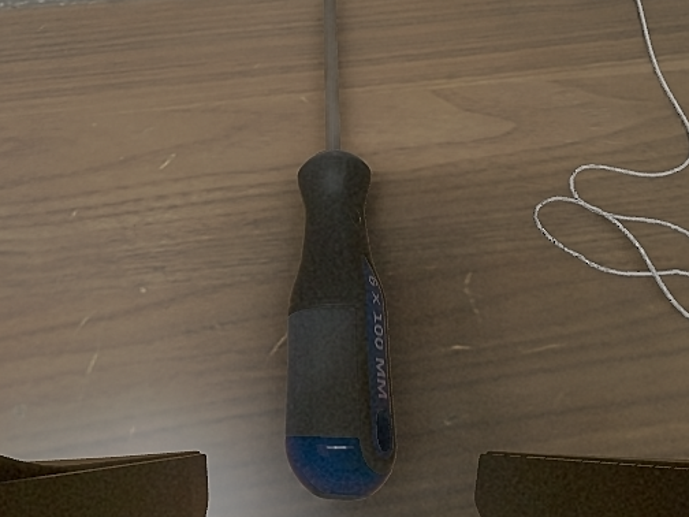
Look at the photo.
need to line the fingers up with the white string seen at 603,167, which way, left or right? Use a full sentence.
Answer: The white string seen at 603,167 is positioned to the gripper's right.
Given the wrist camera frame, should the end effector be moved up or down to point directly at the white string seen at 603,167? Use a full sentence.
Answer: Aiming the end effector at the white string seen at 603,167 requires, in the camera image, a move up.
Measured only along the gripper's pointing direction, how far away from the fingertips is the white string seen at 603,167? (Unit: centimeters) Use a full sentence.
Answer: Along the tool axis, the white string seen at 603,167 sits beyond the tool tip by 12.4cm.
